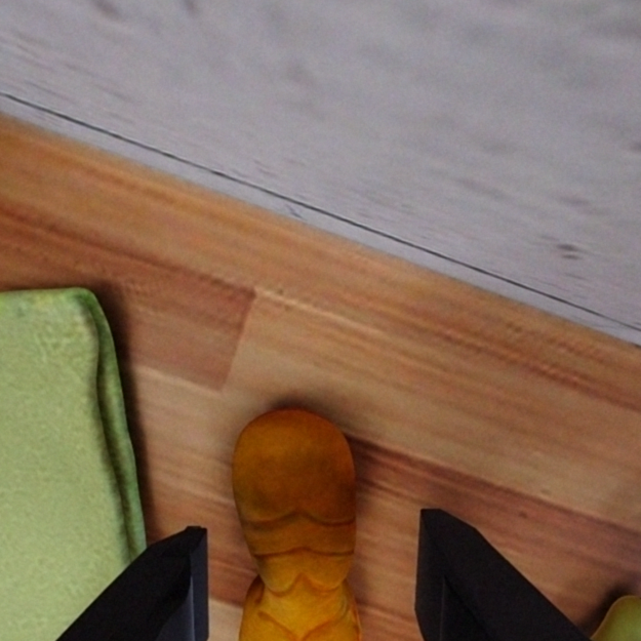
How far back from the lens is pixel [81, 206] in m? 0.075 meters
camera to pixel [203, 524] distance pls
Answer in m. 0.082 meters
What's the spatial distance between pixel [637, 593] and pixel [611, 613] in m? 0.013 meters
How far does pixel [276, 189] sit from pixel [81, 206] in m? 0.055 meters
